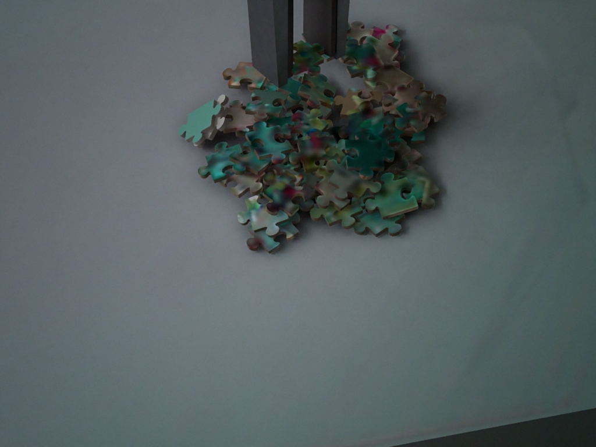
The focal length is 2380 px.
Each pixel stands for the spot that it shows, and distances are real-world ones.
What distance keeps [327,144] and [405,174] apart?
0.098 ft

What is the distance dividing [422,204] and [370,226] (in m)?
0.020

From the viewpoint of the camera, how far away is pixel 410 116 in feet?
2.822

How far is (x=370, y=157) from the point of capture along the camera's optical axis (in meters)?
0.847

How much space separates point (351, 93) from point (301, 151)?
40 millimetres

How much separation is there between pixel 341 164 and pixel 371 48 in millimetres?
60

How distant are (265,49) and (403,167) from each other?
0.215 feet

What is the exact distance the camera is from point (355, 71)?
87.8cm

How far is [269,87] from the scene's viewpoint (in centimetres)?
87.9

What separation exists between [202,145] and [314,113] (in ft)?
0.140

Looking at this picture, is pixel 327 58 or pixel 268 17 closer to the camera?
pixel 268 17

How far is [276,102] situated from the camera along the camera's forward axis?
0.874m

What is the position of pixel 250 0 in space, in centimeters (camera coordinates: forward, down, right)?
(82.3, -7.7, -1.6)

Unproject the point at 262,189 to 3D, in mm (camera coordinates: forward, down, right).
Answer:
(846, -12, -13)

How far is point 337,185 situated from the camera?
33.12 inches

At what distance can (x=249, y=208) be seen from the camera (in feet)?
2.767

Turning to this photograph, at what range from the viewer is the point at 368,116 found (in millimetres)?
865

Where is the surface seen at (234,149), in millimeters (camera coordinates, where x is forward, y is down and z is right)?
(858, -27, -23)

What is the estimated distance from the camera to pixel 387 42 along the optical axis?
2.919ft

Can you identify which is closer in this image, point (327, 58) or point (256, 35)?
point (256, 35)

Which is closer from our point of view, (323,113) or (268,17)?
(268,17)
